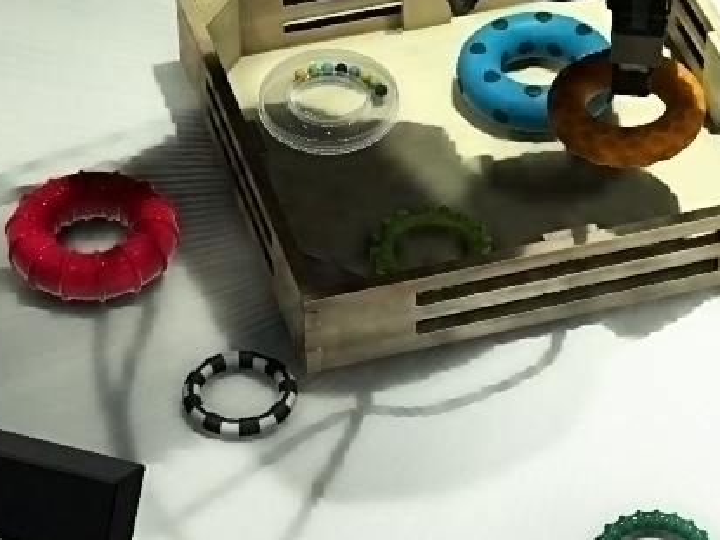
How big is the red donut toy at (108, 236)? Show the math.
Physical span: about 9.6 cm
Edge pixels: (5, 236), (180, 236)
Span in pixels = 180 - 5 = 175 px
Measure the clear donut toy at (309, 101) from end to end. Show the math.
Physical span: about 8.2 cm
Edge pixels: (258, 101), (400, 101)
Span in pixels = 400 - 258 = 142 px
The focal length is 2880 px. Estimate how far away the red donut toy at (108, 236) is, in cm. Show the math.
Depth = focal length * physical span / span in pixels = 2880 * 9.6 / 175 = 158.0 cm
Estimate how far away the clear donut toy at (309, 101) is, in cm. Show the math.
Depth = focal length * physical span / span in pixels = 2880 * 8.2 / 142 = 166.3 cm
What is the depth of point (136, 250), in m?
1.570
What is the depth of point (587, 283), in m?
1.562
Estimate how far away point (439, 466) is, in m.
1.494
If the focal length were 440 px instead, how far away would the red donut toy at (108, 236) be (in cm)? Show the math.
Depth = focal length * physical span / span in pixels = 440 * 9.6 / 175 = 24.1 cm
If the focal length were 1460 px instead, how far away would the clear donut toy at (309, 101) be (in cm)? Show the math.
Depth = focal length * physical span / span in pixels = 1460 * 8.2 / 142 = 84.3 cm
